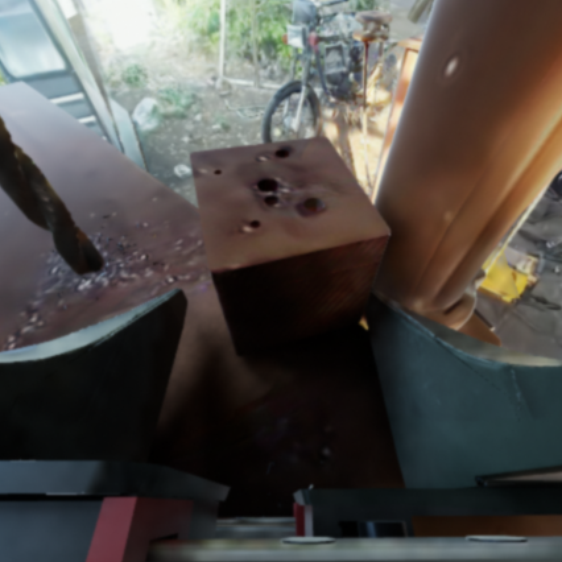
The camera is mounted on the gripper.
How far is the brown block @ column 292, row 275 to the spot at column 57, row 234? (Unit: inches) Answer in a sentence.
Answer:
My estimate is 2.6 inches.
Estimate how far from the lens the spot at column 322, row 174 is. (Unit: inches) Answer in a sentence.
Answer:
Its depth is about 5.1 inches.
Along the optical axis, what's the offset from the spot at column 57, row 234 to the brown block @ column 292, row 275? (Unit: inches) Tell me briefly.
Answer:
1.4 inches, approximately.
